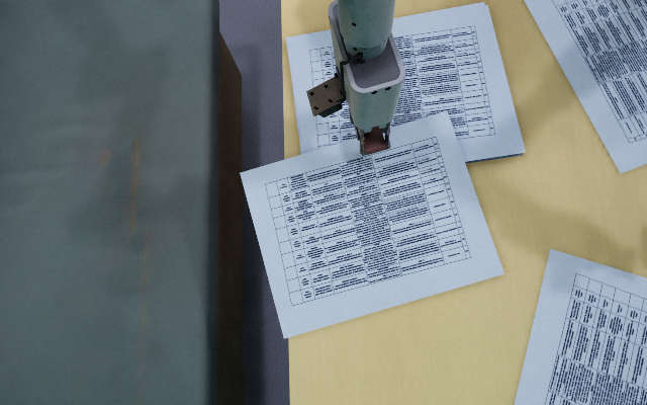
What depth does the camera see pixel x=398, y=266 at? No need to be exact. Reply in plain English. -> Somewhere near 55 centimeters.
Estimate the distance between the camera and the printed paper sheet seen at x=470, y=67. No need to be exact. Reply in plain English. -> Maybe 60 centimeters.
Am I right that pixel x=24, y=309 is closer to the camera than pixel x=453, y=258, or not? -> nope
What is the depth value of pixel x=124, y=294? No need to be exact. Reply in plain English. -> Maybe 87 centimeters.
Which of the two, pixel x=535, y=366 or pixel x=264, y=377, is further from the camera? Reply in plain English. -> I'd go with pixel x=264, y=377.
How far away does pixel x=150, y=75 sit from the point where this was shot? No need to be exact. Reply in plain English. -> Roughly 98 centimeters from the viewpoint.
